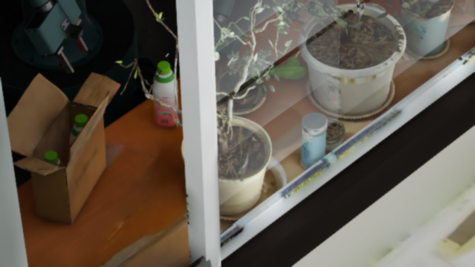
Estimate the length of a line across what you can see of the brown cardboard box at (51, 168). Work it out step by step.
True size ≈ 29.9 cm
Edge pixels: (42, 218), (65, 94)
Size in pixels = sqrt((65 - 42)^2 + (218 - 94)^2) = 126 px
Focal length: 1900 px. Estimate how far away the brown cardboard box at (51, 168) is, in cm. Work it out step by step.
Depth = focal length * true size / size in pixels = 1900 * 29.9 / 126 = 450.9 cm
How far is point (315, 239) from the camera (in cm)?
460.0
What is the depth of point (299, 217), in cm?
453.0
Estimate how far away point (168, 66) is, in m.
4.601
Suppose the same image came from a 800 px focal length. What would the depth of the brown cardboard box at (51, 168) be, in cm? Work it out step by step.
Depth = focal length * true size / size in pixels = 800 * 29.9 / 126 = 189.8 cm
